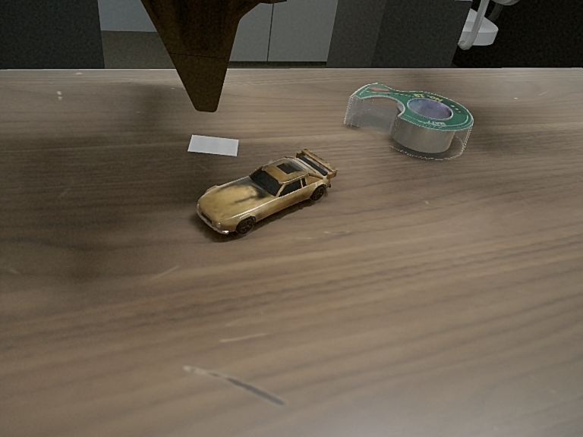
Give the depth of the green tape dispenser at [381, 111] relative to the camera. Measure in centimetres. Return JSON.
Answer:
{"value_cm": 32.6}
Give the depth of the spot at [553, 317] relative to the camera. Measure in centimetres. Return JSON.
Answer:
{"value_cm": 22.1}
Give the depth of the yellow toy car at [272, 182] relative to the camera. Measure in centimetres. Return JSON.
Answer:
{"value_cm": 24.6}
